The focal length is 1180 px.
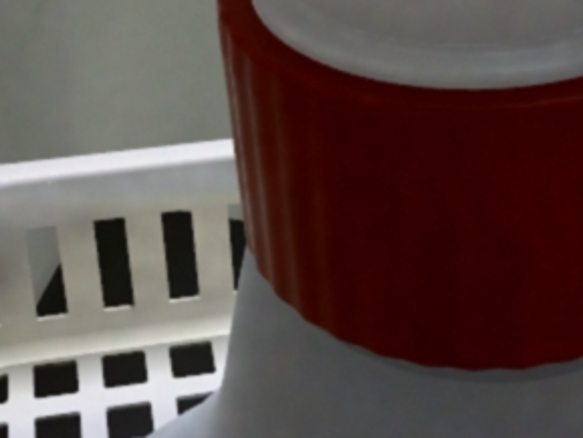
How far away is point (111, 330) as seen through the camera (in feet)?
0.84

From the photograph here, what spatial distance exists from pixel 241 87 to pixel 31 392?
7.64 inches

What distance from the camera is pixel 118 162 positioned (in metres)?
0.24

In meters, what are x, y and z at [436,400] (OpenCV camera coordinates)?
(0.008, 0.010, 0.069)

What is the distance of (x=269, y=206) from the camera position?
0.07 m

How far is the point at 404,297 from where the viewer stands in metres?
0.06

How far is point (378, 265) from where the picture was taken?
0.06 meters

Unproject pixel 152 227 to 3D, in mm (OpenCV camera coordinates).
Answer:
(-29, 2, 248)

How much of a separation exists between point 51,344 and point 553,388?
0.648 ft

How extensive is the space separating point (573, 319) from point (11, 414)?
0.20 m

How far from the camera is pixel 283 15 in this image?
62mm

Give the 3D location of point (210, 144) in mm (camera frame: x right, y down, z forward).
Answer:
(-17, -16, 248)

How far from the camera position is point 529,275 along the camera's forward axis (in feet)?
0.20

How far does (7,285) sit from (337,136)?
0.653 ft

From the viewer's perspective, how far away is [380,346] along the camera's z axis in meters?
0.07

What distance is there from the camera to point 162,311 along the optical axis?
0.26 metres
